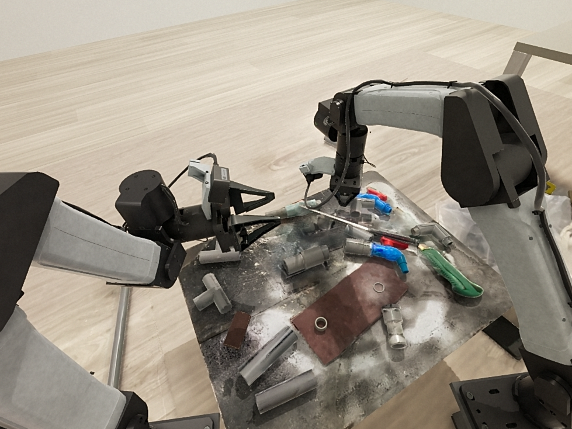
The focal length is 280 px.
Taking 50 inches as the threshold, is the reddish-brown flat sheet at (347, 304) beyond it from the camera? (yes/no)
no
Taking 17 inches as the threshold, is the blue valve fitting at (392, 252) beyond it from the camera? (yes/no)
yes
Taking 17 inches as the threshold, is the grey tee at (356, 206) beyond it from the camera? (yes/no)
yes
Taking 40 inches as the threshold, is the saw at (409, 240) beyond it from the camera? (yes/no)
no
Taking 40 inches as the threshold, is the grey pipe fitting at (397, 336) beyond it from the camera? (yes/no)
no
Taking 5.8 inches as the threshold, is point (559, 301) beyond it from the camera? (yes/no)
yes
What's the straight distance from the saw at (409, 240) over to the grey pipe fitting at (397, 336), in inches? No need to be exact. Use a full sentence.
The real-world distance between the saw at (409, 240) and the grey pipe fitting at (397, 336) is approximately 9 inches.
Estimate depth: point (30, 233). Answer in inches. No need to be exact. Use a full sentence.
The picture puts point (30, 233) at a depth of 8 inches.
